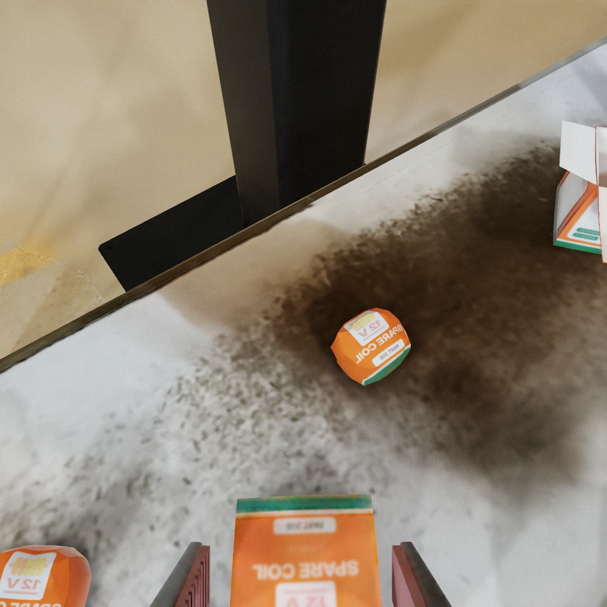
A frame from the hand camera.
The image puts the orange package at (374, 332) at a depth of 0.23m.
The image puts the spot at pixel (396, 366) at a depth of 0.24m.
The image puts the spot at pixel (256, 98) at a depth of 0.52m.
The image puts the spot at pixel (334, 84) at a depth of 0.51m.
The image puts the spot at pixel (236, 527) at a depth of 0.17m.
